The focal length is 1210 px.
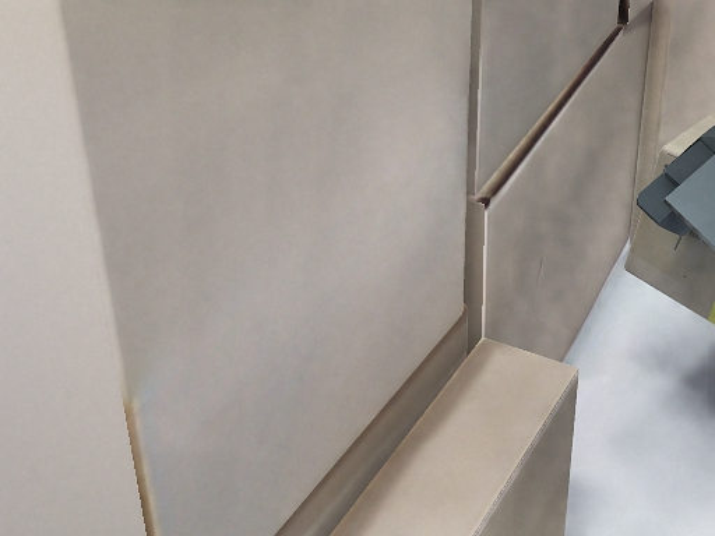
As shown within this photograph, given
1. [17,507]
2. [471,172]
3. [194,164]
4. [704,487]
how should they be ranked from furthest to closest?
[704,487] > [471,172] > [17,507] > [194,164]

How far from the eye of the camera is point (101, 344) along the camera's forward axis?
0.39 meters

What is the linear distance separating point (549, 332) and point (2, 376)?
0.49m

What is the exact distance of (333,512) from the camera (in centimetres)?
57.7

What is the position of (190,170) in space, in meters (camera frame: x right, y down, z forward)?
(-0.055, -0.032, 0.399)

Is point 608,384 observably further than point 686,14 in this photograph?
No

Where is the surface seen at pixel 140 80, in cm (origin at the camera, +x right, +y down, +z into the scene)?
(-6.6, -5.7, 36.5)

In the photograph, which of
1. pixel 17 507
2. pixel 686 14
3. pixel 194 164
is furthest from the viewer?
pixel 686 14

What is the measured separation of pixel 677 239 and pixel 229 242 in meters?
0.40

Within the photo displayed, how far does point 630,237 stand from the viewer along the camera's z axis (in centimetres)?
103.8

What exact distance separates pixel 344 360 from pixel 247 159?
14.0cm

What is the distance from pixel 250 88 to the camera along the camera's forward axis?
16.45 inches

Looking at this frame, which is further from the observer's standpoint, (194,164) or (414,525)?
(414,525)

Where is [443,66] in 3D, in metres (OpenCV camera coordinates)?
(0.039, -0.092, 0.550)

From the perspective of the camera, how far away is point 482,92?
2.049 feet

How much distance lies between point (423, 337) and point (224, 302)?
19.4 centimetres

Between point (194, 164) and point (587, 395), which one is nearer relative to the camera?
point (194, 164)

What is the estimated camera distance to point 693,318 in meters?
0.95

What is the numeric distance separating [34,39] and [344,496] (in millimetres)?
314

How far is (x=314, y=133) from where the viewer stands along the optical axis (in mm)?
464

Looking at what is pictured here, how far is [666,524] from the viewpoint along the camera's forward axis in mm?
771

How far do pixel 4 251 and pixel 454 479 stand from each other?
0.28 m

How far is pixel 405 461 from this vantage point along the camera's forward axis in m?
0.60
